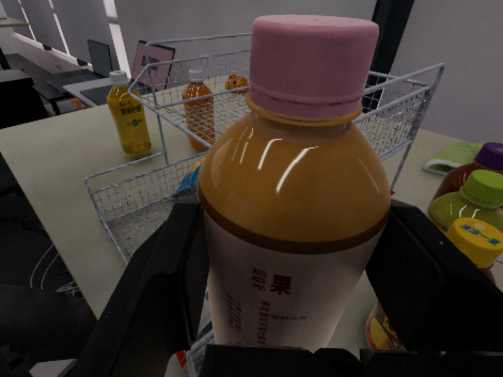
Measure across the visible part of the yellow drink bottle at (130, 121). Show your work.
Physical size ~ 14.2 cm
Edges: (119, 85), (141, 156)
Apparent size = sqrt((141 - 119)**2 + (156 - 85)**2) = 74 px
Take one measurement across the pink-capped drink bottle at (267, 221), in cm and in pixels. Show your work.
Physical size ~ 4.8 cm
Edges: (204, 215), (382, 232)
Apparent size = sqrt((382 - 204)**2 + (232 - 215)**2) = 179 px
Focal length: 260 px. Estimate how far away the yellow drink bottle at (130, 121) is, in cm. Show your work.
Depth = focal length * physical size / apparent size = 260 * 14.2 / 74 = 49.9 cm
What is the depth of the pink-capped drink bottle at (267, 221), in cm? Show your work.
Depth = focal length * physical size / apparent size = 260 * 4.8 / 179 = 7.0 cm
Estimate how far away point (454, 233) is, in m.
0.173
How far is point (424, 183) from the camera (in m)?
0.498
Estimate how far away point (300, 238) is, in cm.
6.2
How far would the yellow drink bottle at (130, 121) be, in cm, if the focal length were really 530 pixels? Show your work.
Depth = focal length * physical size / apparent size = 530 * 14.2 / 74 = 101.7 cm
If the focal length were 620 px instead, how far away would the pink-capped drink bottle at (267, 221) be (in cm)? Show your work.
Depth = focal length * physical size / apparent size = 620 * 4.8 / 179 = 16.6 cm
